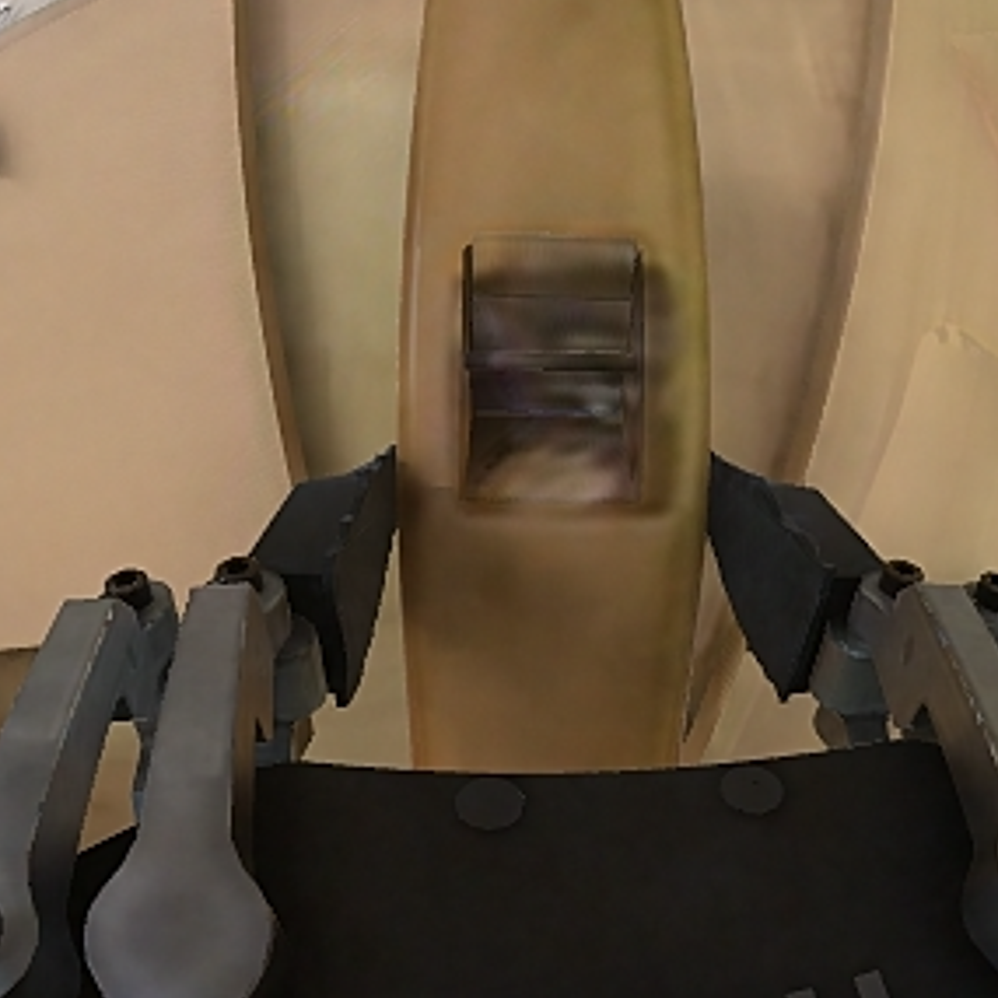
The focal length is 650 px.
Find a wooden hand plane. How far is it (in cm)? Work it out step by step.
Position in the image: (499, 278)
Opposite edges: (400, 353), (709, 353)
Size in pixels = 709 - 400 = 309 px
True size ~ 5.4 cm
Distance = focal length * true size / size in pixels = 650 * 5.4 / 309 = 11.4 cm
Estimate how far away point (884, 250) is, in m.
0.195
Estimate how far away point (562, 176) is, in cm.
11.2
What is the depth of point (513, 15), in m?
0.114
